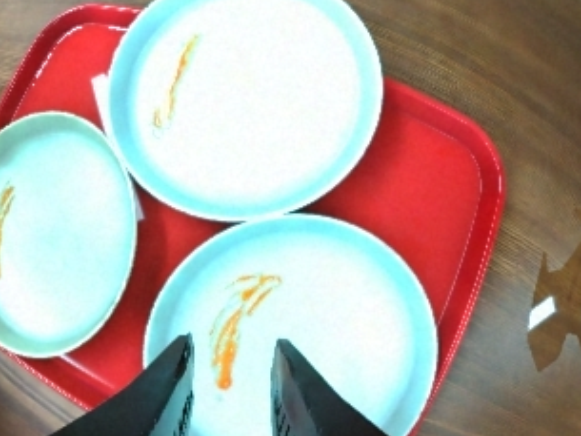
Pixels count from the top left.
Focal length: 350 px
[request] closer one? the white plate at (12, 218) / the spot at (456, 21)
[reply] the white plate at (12, 218)
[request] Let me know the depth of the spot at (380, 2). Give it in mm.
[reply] approximately 260 mm
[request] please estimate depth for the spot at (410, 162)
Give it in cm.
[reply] approximately 23.7 cm
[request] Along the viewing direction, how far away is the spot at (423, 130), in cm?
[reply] approximately 24.1 cm
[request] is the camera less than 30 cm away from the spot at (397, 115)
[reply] yes
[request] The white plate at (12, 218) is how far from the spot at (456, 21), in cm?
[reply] approximately 41.6 cm
